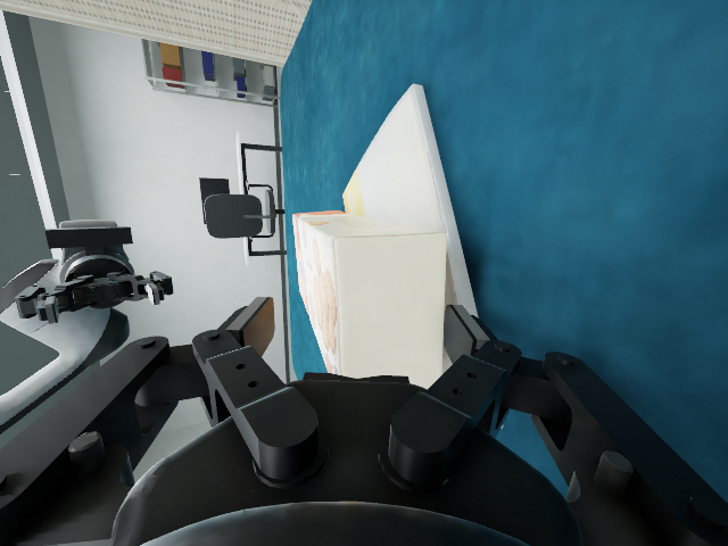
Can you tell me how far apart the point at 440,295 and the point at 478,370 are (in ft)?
0.20

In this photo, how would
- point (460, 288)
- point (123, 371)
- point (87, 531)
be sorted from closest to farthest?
point (87, 531), point (123, 371), point (460, 288)

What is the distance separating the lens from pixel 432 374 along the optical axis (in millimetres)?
151

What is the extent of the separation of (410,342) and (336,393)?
69 millimetres

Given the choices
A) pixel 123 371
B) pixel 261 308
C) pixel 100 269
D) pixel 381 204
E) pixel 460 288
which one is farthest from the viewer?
pixel 100 269

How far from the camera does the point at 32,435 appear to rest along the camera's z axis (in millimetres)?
62

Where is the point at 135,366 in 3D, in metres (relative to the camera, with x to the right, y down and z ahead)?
(-0.065, 0.027, 0.085)

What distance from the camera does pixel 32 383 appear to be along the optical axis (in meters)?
0.46

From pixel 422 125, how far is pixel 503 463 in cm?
17.8

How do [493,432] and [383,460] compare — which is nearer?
[383,460]

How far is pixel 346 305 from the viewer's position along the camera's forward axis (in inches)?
5.03

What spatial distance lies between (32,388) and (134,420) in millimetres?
605

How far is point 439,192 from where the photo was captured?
173 millimetres

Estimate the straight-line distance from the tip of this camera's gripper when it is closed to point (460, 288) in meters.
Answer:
0.06

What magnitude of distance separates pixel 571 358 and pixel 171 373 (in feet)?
0.42

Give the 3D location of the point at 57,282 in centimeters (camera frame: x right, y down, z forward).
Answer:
(-48.3, 1.5, 46.7)

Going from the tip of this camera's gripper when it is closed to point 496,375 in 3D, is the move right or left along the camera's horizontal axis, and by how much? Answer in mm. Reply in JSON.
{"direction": "right", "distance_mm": 38}

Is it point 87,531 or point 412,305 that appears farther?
point 412,305

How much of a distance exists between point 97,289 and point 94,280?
0.03 meters

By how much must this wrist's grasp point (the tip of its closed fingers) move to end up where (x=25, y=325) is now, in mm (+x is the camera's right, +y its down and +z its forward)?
(-515, 60, 299)

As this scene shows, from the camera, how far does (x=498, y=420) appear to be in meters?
0.10

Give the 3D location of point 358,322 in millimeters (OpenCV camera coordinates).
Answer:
(-2, 22, 131)

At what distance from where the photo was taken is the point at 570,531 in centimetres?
5.0

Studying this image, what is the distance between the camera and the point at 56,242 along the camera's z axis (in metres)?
0.40

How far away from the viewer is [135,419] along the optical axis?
0.265 ft

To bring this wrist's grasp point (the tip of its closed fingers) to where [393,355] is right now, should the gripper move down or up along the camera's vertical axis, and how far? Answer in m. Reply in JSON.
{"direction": "down", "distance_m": 0.018}

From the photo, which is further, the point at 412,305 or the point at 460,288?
the point at 460,288
